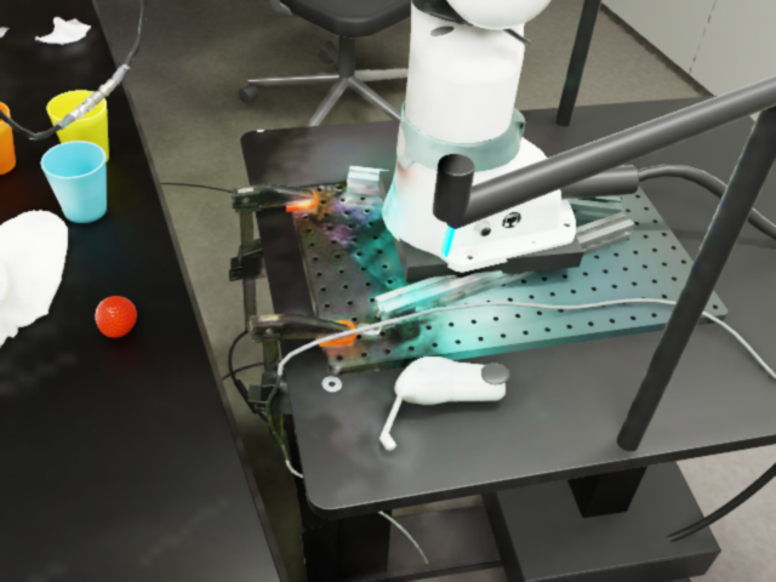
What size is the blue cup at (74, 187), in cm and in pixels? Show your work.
Real size ≈ 10.6 cm
Opposite edges: (72, 141), (76, 222)
Size in pixels = √((76 - 72)² + (222 - 141)²) = 81 px
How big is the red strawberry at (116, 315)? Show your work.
Real size ≈ 4.7 cm
Opposite edges: (116, 295), (116, 336)
Size in pixels = 336 - 295 = 41 px
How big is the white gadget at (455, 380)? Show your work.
Real size ≈ 10.9 cm
Opposite edges: (396, 380), (506, 380)
Size in pixels = 506 - 396 = 110 px
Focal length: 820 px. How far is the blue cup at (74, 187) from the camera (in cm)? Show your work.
Distance = focal length × real size / size in pixels = 820 × 10.6 / 81 = 107.3 cm
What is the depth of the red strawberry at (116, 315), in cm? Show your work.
Distance = focal length × real size / size in pixels = 820 × 4.7 / 41 = 94.0 cm
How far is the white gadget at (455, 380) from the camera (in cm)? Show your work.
Distance = focal length × real size / size in pixels = 820 × 10.9 / 110 = 81.3 cm
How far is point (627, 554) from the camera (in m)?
1.397
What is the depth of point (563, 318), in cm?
90.4
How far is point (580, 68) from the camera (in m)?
1.132
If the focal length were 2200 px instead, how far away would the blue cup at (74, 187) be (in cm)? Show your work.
Distance = focal length × real size / size in pixels = 2200 × 10.6 / 81 = 287.9 cm
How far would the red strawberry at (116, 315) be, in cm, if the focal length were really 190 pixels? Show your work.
Distance = focal length × real size / size in pixels = 190 × 4.7 / 41 = 21.8 cm
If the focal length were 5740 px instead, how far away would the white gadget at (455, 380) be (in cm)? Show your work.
Distance = focal length × real size / size in pixels = 5740 × 10.9 / 110 = 568.8 cm
